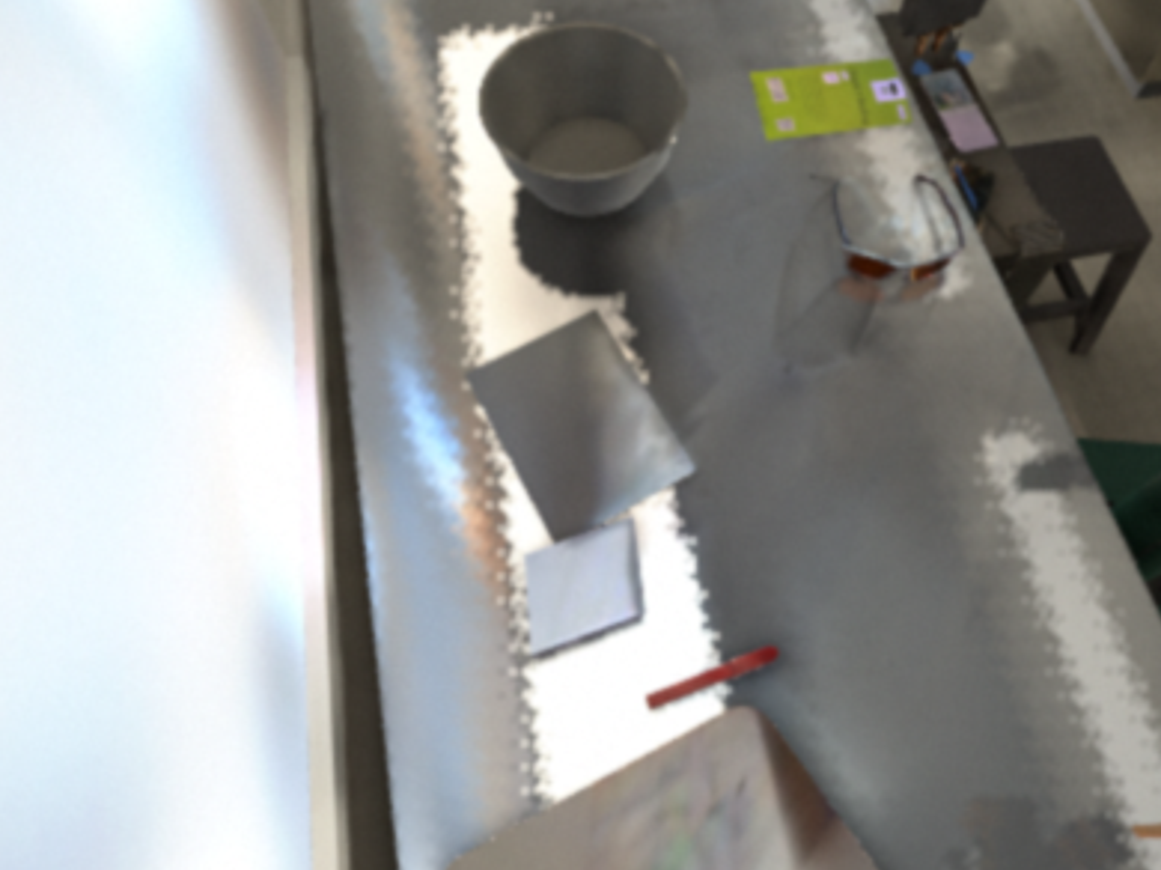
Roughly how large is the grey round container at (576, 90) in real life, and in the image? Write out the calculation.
True size ≈ 22.7 cm
Edges: (515, 178), (651, 41)
Size in pixels = √((651 − 515)² + (178 − 41)²) = 193 px
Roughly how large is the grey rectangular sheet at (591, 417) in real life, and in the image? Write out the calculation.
True size ≈ 15.9 cm
Edges: (510, 461), (645, 389)
Size in pixels = √((645 − 510)² + (461 − 389)²) = 153 px
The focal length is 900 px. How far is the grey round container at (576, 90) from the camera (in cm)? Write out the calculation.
Depth = focal length × true size / size in pixels = 900 × 22.7 / 193 = 105.9 cm
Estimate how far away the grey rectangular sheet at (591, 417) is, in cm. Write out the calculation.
Depth = focal length × true size / size in pixels = 900 × 15.9 / 153 = 93.5 cm
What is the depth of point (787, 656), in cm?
85.0
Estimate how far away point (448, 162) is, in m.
1.088
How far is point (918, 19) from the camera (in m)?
1.379
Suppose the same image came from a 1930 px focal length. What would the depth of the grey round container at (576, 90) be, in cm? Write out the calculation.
Depth = focal length × true size / size in pixels = 1930 × 22.7 / 193 = 227.0 cm
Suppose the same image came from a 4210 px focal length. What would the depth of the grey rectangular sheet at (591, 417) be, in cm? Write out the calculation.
Depth = focal length × true size / size in pixels = 4210 × 15.9 / 153 = 437.5 cm
